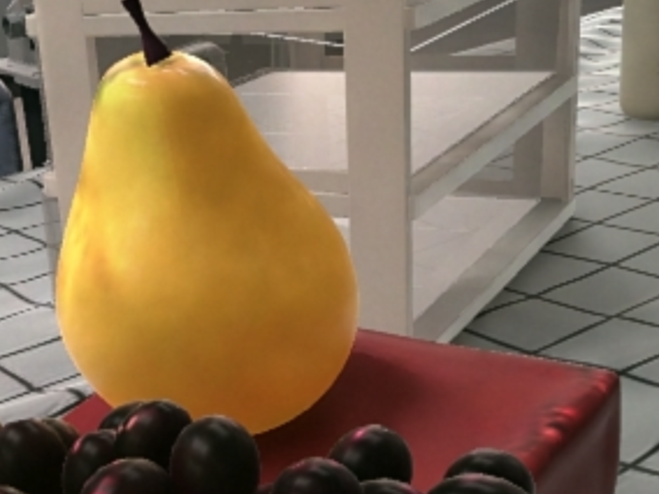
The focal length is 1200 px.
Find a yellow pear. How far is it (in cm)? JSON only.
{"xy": [165, 244], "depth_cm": 26.1}
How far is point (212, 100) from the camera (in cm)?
26.3
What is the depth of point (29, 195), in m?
0.706
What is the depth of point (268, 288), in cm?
26.4
